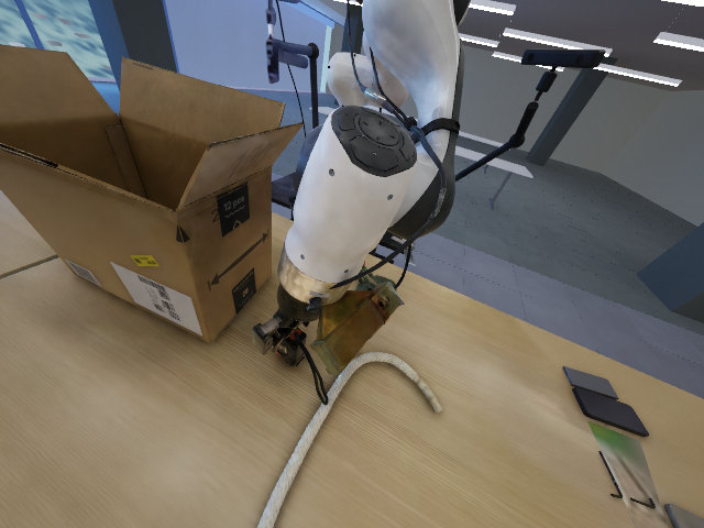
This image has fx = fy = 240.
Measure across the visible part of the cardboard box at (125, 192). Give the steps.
True size ≈ 40.8 cm
Edges: (99, 286), (161, 68)
Apparent size = √((161 − 99)² + (286 − 68)²) = 227 px
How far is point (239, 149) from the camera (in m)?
0.253
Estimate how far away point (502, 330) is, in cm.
58.7
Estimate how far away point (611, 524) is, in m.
0.336
